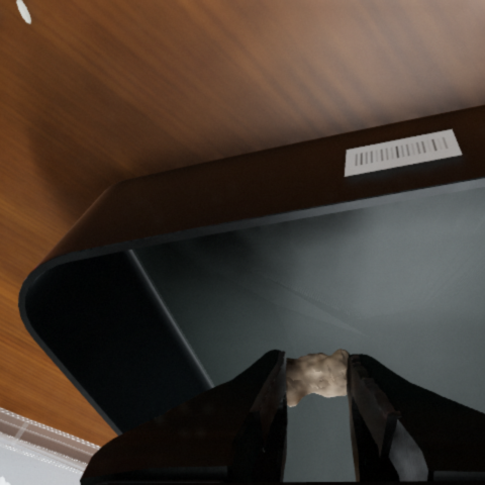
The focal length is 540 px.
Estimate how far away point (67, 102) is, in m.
0.147
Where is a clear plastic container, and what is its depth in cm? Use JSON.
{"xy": [32, 429], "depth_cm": 24.0}
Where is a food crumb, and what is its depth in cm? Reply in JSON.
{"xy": [311, 371], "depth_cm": 14.7}
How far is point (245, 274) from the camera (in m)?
0.183
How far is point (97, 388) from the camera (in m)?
0.163
